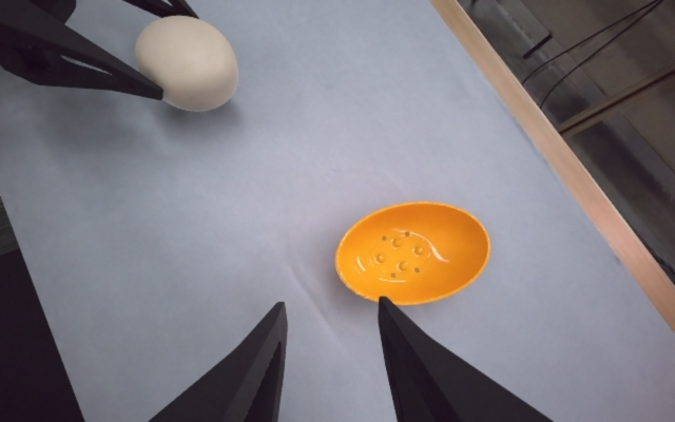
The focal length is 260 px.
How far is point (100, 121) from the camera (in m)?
0.229
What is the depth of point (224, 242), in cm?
22.3
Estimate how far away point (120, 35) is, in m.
0.255
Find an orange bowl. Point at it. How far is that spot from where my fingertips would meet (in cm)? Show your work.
Where the fingertips would meet: pixel (332, 310), depth ≈ 10.9 cm
Orange bowl: pixel (426, 254), depth ≈ 23.2 cm
Forward = object depth − fingertip depth = 23.2 − 10.9 = 12.3 cm
Right of the fingertips ≈ 8.3 cm
Down from the fingertips ≈ -0.3 cm
Distance = √(forward² + right² + down²) = √(12.3² + 8.3² + (-0.3)²) = 14.8 cm
